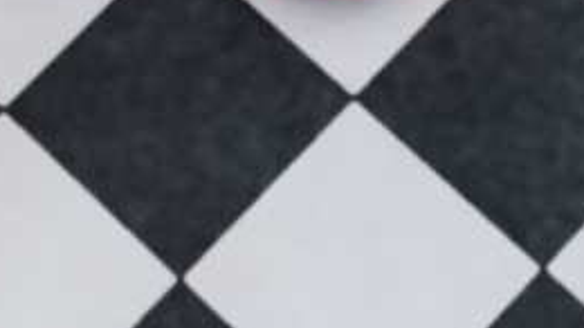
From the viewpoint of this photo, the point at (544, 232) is 0.110 m away.
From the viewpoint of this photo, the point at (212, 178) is 0.111 m away.
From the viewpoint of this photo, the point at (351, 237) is 0.110 m away.
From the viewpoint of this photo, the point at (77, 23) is 0.114 m away.
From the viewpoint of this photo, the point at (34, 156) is 0.112 m away.
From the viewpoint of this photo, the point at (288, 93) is 0.112 m away.
